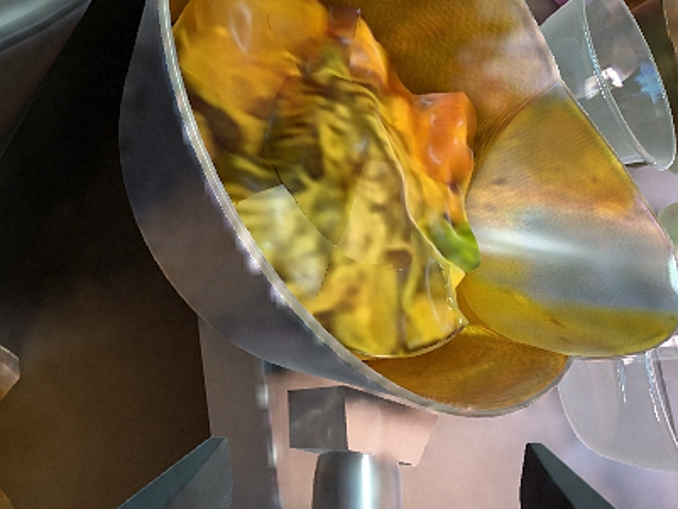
The distance from the camera to pixel [376, 352] is 18.5 cm.
In camera coordinates, pixel [607, 215] has a depth of 28.1 cm.
The distance from the camera to pixel [431, 166] comes out to 26.9 cm.
The estimated depth of pixel [342, 36] from the camera is 24.5 cm.
Along the camera's viewing axis, pixel [142, 122] is 14.3 cm out.
distance from pixel [672, 191] to pixel [29, 2] is roughly 72.4 cm
